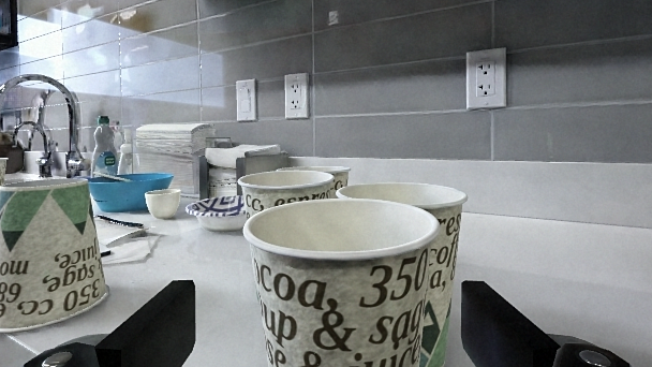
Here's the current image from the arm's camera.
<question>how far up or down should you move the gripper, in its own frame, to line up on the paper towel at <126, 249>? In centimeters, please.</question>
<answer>down 8.7 cm</answer>
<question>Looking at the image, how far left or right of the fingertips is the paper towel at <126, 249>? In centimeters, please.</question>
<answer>left 27.7 cm</answer>
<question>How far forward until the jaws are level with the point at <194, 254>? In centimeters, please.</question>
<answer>31.4 cm</answer>
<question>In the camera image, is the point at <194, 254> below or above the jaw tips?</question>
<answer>above</answer>
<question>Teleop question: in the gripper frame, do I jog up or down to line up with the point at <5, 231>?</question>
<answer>down</answer>
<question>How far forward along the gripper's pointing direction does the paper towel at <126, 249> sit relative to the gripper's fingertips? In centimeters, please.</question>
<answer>33.0 cm</answer>
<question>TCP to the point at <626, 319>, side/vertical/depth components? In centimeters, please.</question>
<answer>right 24.6 cm, down 8.9 cm, forward 15.2 cm</answer>
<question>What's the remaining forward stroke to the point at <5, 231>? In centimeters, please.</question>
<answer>15.0 cm</answer>
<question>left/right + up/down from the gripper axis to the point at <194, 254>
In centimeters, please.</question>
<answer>left 17.6 cm, down 8.9 cm</answer>
